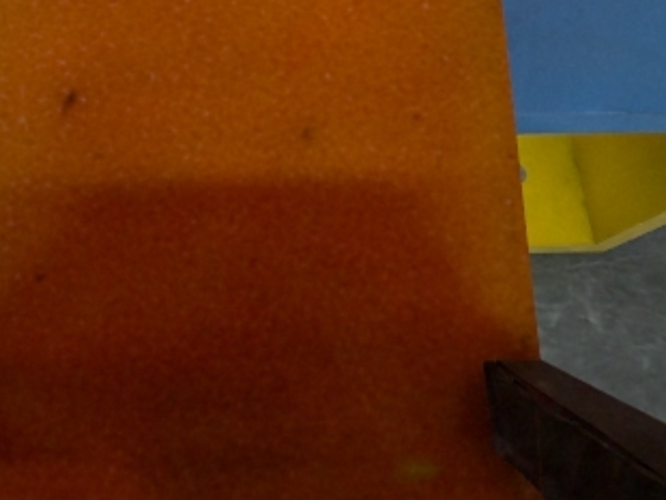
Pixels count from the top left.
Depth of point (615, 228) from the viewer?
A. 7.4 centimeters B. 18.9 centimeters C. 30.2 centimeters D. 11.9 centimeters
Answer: C. 30.2 centimeters
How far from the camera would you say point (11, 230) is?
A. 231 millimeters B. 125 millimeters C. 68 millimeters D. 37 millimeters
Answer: C. 68 millimeters
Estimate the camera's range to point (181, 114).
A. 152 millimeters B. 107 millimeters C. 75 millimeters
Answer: C. 75 millimeters
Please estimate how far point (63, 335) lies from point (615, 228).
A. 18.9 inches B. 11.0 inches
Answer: B. 11.0 inches
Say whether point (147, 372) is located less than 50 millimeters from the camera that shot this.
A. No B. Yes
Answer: A. No
